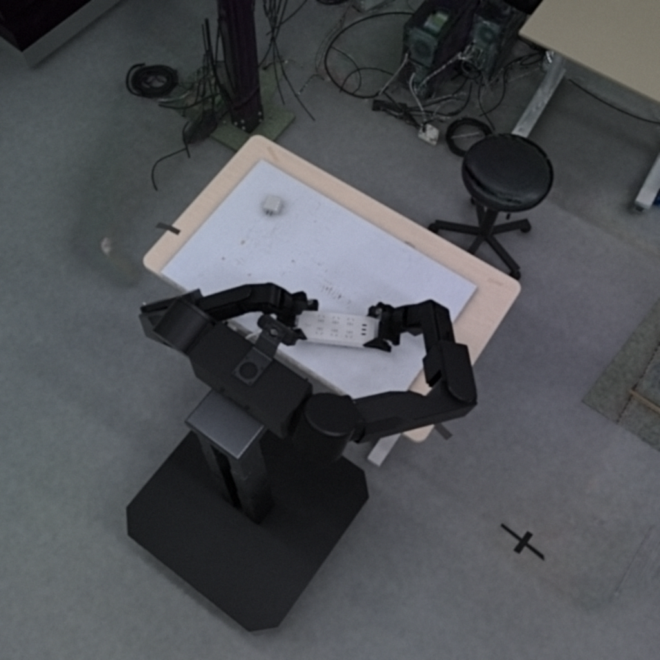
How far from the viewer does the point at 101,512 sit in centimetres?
273.1

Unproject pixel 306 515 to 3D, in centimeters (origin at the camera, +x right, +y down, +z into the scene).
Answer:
(-7.5, 59.0, 249.2)

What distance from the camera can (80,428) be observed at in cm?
285.5

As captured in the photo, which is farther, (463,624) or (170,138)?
(170,138)

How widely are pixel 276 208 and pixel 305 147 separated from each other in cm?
110.5

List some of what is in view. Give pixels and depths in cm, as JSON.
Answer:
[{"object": "stool", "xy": [504, 170], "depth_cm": 273.0}]

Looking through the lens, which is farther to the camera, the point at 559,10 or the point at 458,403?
the point at 559,10

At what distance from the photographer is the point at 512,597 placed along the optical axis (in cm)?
264.5

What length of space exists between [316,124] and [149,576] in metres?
1.992

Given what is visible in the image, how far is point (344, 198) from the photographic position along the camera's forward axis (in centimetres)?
246.0

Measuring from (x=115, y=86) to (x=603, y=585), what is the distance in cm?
285.3

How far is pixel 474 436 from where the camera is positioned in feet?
9.446

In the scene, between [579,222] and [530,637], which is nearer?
[530,637]

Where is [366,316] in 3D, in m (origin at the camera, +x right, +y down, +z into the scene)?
(0.103, -0.037, 2.219)

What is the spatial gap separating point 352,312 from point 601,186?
1637 millimetres

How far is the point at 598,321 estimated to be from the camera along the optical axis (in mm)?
3086

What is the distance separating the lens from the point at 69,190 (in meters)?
3.284

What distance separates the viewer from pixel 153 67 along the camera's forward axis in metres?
3.544
